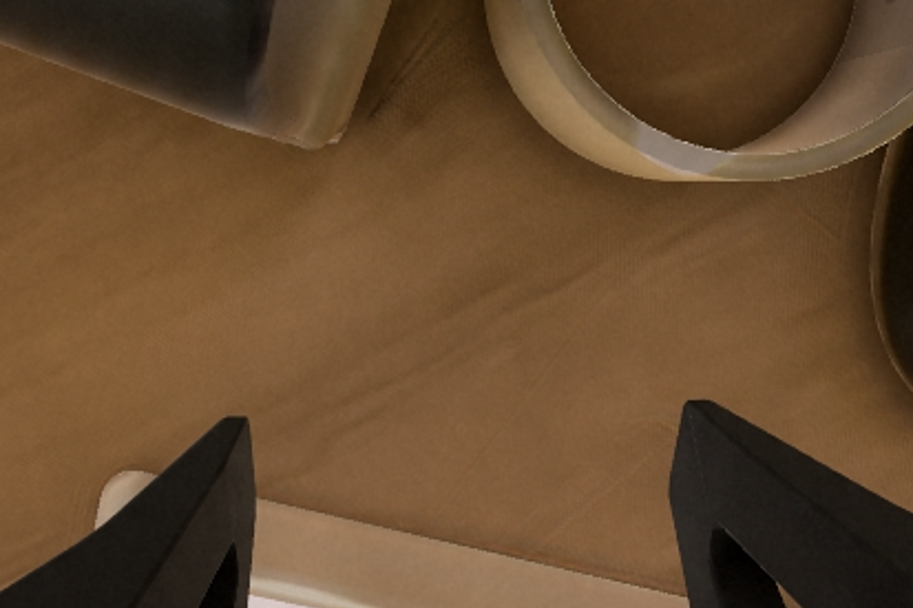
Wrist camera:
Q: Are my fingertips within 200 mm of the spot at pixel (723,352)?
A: yes
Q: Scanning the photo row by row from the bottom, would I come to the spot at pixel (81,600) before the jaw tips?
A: Yes.
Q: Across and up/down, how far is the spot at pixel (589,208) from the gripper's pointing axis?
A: It's 38 mm to the right and 25 mm down.
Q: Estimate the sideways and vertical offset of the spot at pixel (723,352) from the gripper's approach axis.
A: The sideways and vertical offset from the gripper's axis to the spot at pixel (723,352) is 71 mm to the right and 56 mm down.
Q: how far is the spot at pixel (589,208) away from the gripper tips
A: Estimated at 125 mm.
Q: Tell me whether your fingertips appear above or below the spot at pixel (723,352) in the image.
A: The fingertips appear below the spot at pixel (723,352) in the image.
